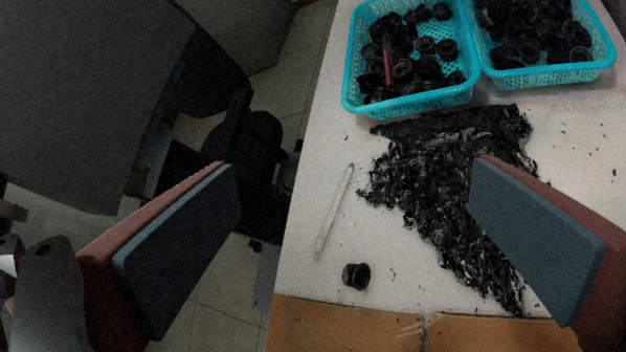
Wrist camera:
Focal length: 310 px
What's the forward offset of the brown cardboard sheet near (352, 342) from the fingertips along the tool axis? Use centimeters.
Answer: It's 18.0 centimeters.
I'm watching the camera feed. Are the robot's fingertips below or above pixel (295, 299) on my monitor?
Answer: In the frame, the robot's fingertips are above pixel (295, 299).
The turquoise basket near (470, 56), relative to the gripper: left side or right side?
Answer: Right.
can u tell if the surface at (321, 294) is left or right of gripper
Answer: Left, I think.
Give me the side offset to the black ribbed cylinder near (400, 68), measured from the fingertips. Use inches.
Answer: Looks like 3.4 inches to the right.
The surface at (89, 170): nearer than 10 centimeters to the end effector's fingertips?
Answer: No
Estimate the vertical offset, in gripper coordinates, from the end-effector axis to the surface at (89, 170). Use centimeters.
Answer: The up/down offset of the surface at (89, 170) from the tool axis, in gripper coordinates, is 2.7 centimeters down.
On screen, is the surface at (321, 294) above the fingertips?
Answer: No.
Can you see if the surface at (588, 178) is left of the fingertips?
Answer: No
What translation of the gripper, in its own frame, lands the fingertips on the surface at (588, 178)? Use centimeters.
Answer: Go 30.3 centimeters to the right, 4.8 centimeters down and 17.8 centimeters forward.
